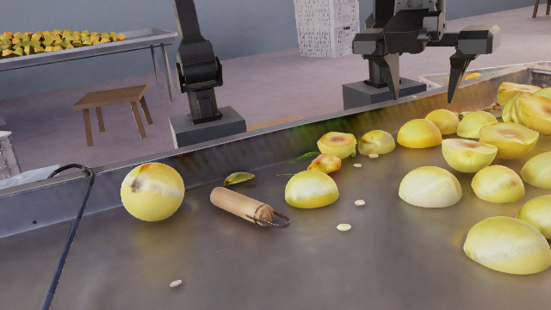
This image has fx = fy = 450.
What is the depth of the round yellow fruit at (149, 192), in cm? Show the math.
Real size ≈ 7.0 cm
Edge pixels: (120, 192), (184, 192)
Size in pixels = 184 - 120 = 64 px
Distance from the camera = focal length × real size / size in pixels = 450 × 7.0 / 64 = 49.2 cm
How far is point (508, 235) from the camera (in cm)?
37.6
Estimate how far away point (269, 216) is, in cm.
48.5
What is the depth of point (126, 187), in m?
0.507
